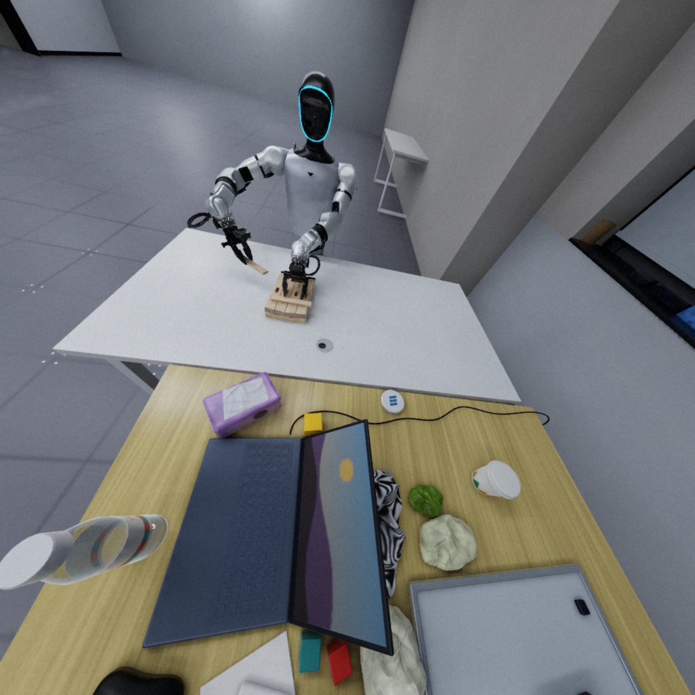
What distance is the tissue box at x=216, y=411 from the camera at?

46.0 centimeters

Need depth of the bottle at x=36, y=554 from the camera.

20.2 centimeters

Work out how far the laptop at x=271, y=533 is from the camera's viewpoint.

39.4 centimeters

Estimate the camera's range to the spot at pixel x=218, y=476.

42.9 centimeters

